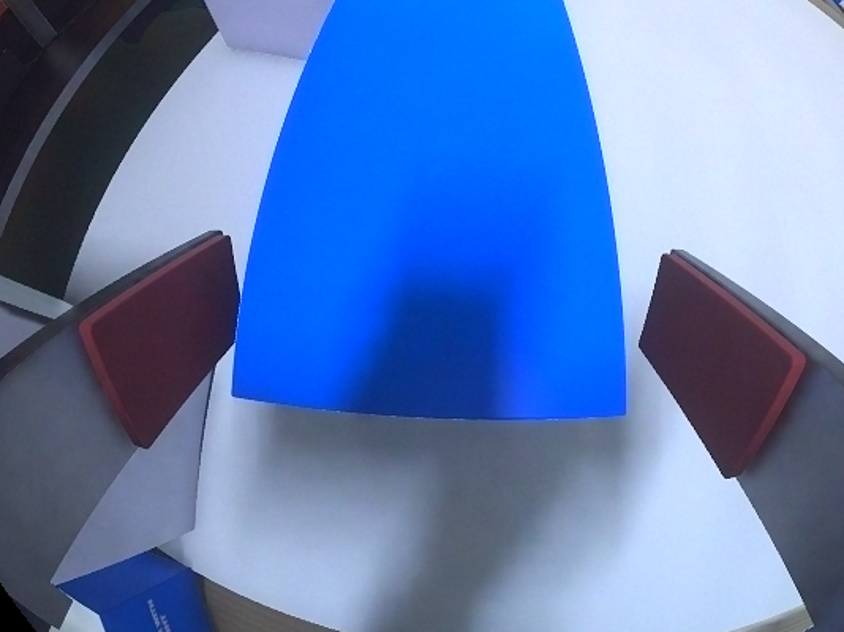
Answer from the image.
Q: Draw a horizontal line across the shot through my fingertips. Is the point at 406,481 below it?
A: yes
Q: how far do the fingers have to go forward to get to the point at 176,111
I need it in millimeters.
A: 158
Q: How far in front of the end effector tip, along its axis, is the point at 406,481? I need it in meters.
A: 0.028
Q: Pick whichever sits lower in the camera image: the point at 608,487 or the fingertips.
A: the point at 608,487
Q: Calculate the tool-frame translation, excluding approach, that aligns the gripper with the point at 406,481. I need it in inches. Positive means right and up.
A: (-0.7, -3.9)
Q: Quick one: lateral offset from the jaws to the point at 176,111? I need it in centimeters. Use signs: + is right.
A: -19.7
